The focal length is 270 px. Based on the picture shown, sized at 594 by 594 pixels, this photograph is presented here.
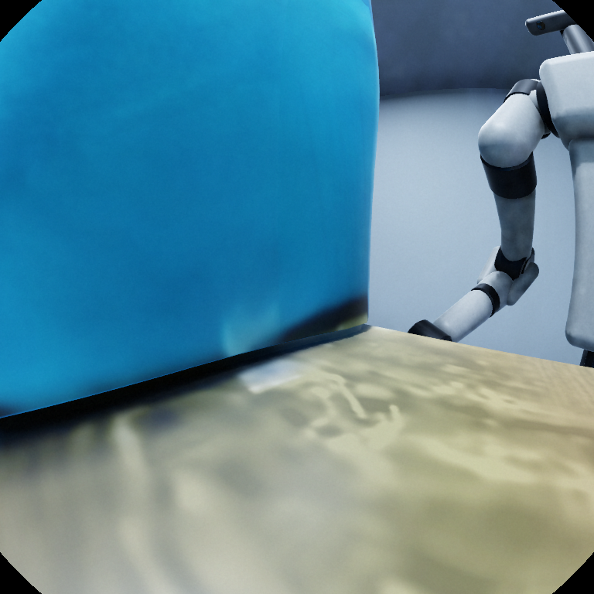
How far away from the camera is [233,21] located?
101 millimetres

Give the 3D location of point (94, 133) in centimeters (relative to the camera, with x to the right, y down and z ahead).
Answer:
(-9.8, -7.9, 8.7)

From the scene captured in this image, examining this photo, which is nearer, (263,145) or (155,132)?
(155,132)

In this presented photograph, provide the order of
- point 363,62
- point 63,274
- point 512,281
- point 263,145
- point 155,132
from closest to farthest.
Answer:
point 63,274
point 155,132
point 263,145
point 363,62
point 512,281

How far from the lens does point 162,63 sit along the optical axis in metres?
0.092

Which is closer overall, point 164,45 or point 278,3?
point 164,45

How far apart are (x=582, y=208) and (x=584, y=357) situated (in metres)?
0.249

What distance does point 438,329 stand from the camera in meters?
0.371

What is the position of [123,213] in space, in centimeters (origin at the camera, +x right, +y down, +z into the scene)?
(-7.9, -3.8, 10.1)

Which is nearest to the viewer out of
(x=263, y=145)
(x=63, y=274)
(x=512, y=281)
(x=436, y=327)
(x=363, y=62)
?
(x=63, y=274)

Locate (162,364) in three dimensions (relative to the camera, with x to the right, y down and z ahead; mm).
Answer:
(-55, 28, 98)

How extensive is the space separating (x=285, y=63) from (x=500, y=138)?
0.297 metres

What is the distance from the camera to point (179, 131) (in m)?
0.111

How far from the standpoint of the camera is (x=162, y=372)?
9.7 cm

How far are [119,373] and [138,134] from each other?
11.1cm

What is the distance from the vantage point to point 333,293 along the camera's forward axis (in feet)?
0.583

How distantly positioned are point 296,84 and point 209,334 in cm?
16.6

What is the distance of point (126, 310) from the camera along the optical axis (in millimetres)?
96

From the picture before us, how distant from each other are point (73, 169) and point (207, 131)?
7.2 cm

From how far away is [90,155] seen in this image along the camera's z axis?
89 mm

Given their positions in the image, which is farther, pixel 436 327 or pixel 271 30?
pixel 436 327

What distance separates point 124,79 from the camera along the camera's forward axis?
0.278ft

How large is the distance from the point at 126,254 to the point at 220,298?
0.050 meters
